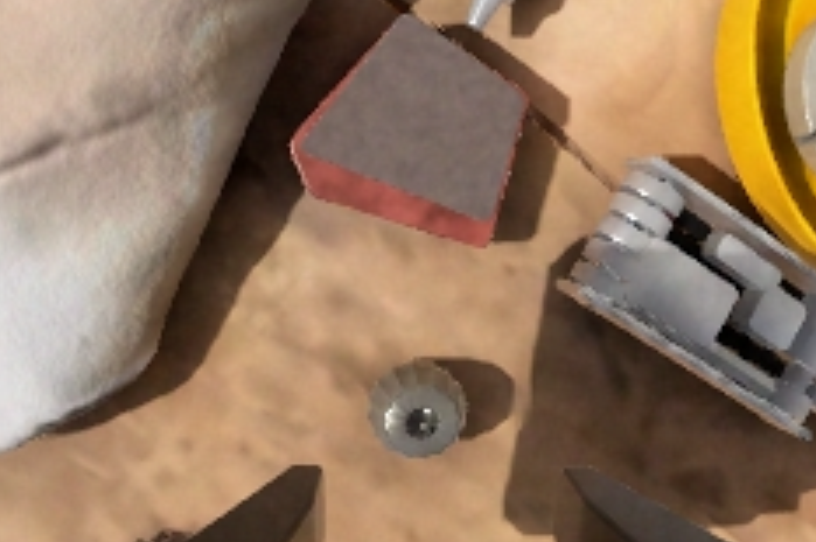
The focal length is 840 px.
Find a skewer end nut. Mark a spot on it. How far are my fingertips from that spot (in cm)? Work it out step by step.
Where the fingertips would meet: at (440, 504), depth ≈ 11.0 cm
Skewer end nut: at (397, 403), depth ≈ 14.8 cm
Ahead = object depth - fingertip depth = 14.8 - 11.0 = 3.8 cm
Right of the fingertips ≈ -0.5 cm
Down from the fingertips ≈ -1.0 cm
Straight-line distance = sqrt(ahead^2 + right^2 + down^2) = sqrt(3.8^2 + (-0.5)^2 + (-1.0)^2) = 4.0 cm
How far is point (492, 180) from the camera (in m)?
0.145
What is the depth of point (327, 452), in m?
0.163
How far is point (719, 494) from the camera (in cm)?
17.0
